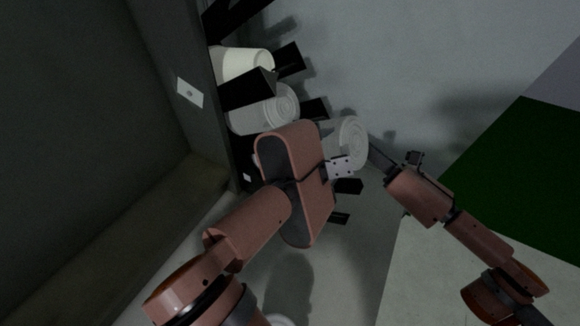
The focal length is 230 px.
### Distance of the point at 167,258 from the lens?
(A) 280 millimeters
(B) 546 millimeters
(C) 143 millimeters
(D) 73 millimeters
(B)

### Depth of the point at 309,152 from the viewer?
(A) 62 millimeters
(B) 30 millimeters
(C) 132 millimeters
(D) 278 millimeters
(D)

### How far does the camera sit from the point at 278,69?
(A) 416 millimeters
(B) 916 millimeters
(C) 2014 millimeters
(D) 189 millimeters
(A)

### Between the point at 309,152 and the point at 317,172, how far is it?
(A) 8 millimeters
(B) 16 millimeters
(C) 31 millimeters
(C)

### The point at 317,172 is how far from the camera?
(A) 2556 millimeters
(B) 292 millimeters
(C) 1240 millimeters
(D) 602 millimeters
(B)

